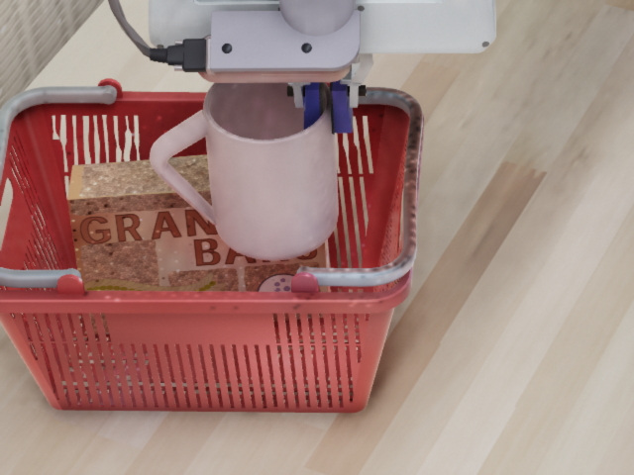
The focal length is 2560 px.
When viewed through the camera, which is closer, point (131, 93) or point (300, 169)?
point (300, 169)

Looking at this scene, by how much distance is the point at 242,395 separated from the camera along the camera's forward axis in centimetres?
167.1

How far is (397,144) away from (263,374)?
0.185 metres

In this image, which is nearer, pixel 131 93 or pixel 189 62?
pixel 189 62

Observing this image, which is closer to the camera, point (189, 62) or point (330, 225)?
point (189, 62)

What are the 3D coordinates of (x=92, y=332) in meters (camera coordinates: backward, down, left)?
(-1.593, 0.059, 0.140)

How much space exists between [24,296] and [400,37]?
0.938 feet

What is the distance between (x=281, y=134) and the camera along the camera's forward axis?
1586 mm

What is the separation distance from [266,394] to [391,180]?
0.565 ft

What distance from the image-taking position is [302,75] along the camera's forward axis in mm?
1452

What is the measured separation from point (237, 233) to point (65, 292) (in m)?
0.110

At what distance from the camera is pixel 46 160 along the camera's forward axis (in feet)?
5.640

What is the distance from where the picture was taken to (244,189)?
1.523m

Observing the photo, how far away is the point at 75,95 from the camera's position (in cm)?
168.3

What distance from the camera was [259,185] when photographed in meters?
1.517

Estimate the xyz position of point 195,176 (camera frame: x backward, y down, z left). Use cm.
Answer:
(-164.8, -3.9, 7.8)

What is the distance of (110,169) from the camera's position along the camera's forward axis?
1657 millimetres

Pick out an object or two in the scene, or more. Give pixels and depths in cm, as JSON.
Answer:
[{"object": "red basket", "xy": [154, 319], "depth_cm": 157.8}, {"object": "pink mug", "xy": [260, 181], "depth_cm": 151.5}]
